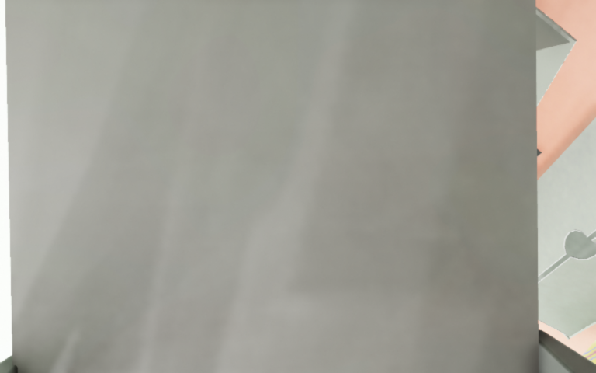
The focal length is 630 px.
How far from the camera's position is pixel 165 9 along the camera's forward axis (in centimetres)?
10.3

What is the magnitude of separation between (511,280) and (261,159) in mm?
45

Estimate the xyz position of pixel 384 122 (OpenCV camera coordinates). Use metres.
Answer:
(0.014, -0.010, 0.103)

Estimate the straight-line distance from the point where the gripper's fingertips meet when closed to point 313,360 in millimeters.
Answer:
13

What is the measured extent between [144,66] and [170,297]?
38mm

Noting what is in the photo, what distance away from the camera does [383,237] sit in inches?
4.08

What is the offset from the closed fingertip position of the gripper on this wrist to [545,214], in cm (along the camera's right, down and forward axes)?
(16.2, -1.5, 29.2)

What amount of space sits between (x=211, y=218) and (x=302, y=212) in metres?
0.015

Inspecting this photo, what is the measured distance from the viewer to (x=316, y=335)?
0.340ft

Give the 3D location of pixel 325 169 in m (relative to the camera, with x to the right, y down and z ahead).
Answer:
(0.004, -0.003, 0.103)

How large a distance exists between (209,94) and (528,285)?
0.061 meters

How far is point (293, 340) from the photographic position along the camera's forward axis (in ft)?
0.340

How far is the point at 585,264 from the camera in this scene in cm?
39.3

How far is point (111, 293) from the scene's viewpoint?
10.3cm

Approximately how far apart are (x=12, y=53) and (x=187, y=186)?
0.116ft

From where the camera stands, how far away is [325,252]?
0.103 meters

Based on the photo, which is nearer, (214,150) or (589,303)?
(214,150)

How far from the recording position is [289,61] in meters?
0.103

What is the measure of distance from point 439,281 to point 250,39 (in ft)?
0.164

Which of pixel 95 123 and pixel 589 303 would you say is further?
pixel 589 303

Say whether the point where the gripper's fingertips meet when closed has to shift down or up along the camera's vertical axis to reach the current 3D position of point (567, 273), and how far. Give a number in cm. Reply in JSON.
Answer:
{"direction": "down", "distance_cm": 2.4}

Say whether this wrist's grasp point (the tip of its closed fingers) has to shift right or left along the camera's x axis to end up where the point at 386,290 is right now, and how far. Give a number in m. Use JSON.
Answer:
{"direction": "right", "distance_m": 0.018}

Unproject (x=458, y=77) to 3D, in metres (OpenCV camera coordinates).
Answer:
(0.026, -0.018, 0.103)

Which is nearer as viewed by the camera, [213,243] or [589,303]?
[213,243]

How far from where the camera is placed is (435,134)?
103 mm
